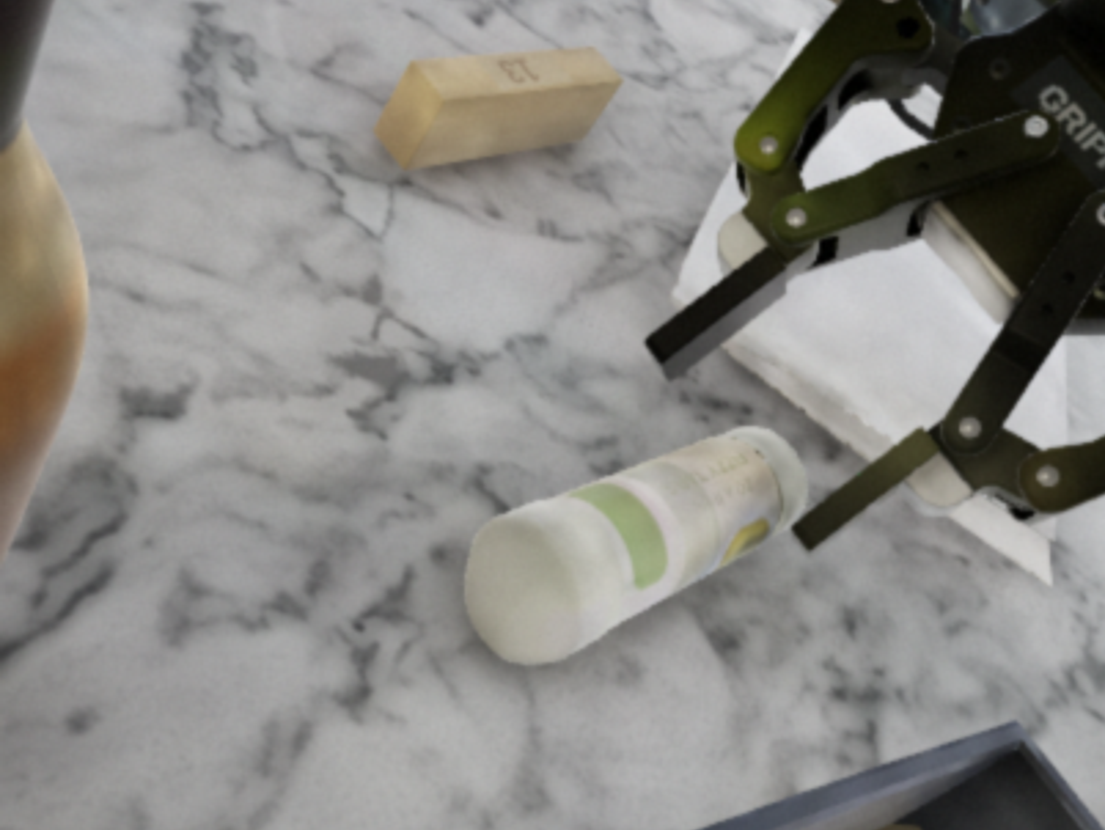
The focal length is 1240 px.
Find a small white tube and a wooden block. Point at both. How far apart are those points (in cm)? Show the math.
Small white tube: pixel (531, 603), depth ≈ 23.6 cm
Wooden block: pixel (460, 125), depth ≈ 32.5 cm
Gap across the image ≈ 11.5 cm
Depth gap = 32.5 − 23.6 = 8.9 cm
Distance = √(gap across the image² + depth gap²) = √(11.5² + 8.9²) = 14.5 cm
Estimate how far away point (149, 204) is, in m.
0.270
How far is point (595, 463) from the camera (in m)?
0.299
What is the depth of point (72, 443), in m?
0.225
